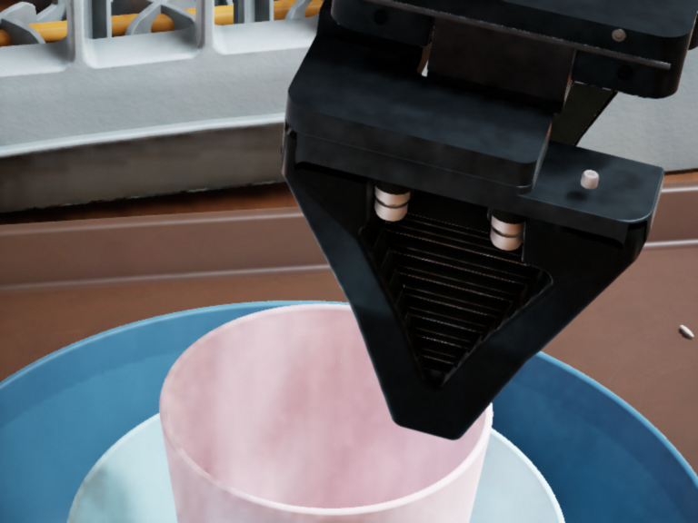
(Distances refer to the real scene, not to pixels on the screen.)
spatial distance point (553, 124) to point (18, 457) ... 0.174m.
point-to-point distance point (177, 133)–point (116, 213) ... 0.043m.
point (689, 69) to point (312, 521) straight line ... 0.311m.
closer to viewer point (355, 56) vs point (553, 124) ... Point (355, 56).
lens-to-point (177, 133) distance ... 0.799m.
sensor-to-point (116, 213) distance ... 0.827m.
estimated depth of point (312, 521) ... 0.570m.
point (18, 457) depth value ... 0.672m.
